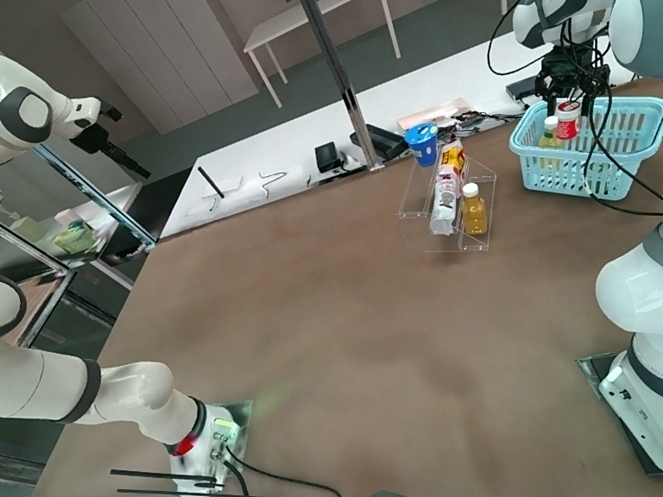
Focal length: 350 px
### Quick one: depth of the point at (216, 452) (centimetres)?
around 88.1 cm

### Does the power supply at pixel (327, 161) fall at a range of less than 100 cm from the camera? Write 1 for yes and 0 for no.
0

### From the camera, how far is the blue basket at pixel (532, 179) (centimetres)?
around 104.2 cm

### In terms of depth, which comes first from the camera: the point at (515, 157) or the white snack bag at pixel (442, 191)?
the white snack bag at pixel (442, 191)

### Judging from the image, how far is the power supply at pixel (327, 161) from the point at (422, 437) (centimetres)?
around 118.5 cm

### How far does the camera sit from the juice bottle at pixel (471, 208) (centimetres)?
around 98.6 cm

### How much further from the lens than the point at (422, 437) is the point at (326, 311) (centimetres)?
around 32.9 cm

